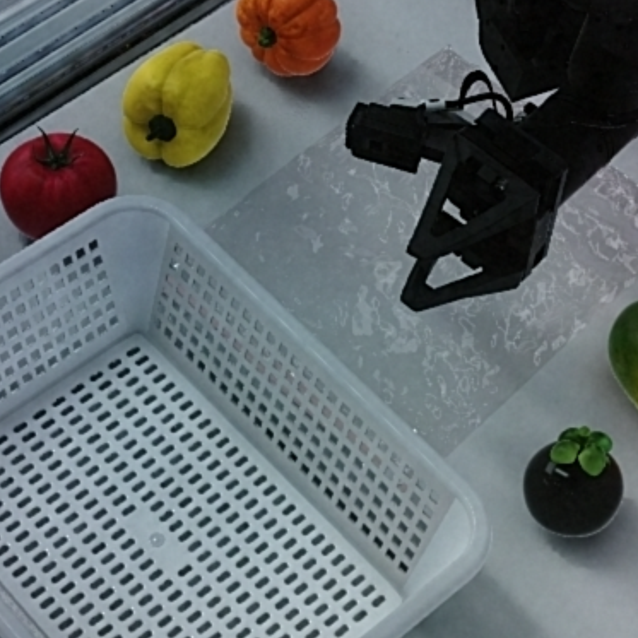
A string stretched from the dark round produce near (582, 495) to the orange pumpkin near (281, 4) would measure 442 mm.
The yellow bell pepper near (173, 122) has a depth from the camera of 1254 mm.
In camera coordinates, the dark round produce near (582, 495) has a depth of 1086 mm.
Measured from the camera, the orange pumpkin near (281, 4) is 1288 mm away.
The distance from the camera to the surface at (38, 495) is 1119 mm.
